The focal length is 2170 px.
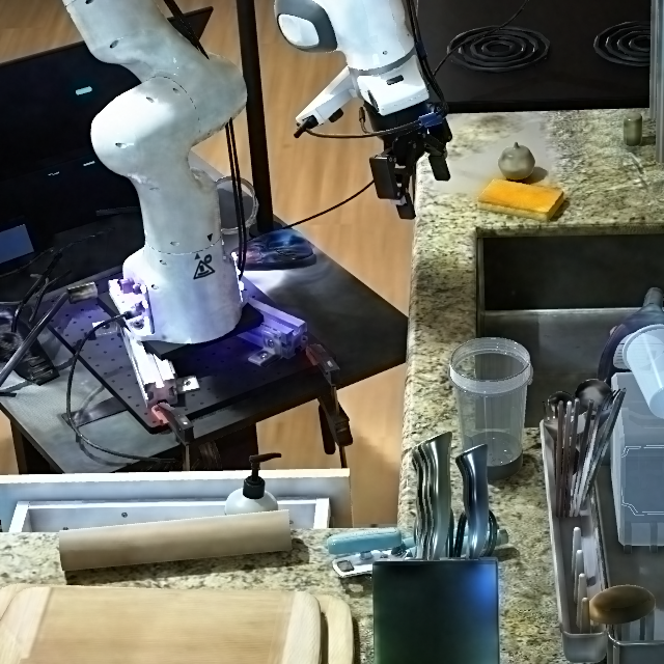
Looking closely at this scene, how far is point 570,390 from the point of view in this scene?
10.303ft

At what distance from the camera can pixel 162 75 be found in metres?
2.969

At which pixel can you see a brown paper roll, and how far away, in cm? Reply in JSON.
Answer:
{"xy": [183, 542], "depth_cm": 257.9}

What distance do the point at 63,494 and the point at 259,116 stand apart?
79.7 centimetres

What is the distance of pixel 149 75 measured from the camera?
2997 millimetres

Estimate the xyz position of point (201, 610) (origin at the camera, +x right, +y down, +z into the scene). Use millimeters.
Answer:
(-148, 317, 2475)

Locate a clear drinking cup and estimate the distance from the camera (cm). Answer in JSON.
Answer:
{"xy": [492, 383], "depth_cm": 260.7}

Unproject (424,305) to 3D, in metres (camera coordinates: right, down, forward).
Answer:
(0.131, -0.037, 3.061)

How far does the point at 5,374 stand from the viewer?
314.2cm

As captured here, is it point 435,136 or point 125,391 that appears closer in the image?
point 435,136

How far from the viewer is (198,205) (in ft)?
9.899

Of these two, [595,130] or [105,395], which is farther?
[595,130]

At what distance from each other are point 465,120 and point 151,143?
30.77 inches

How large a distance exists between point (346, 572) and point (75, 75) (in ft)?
3.382

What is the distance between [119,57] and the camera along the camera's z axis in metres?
2.951

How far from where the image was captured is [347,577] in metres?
2.562

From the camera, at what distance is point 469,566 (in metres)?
2.218

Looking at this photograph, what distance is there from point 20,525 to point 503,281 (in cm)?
88.0

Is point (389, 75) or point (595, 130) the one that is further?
point (595, 130)

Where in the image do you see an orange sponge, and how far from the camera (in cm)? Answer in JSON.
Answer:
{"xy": [519, 204], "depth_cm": 324.9}

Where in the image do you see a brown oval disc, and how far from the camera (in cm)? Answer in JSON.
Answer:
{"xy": [627, 602], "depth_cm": 231.5}
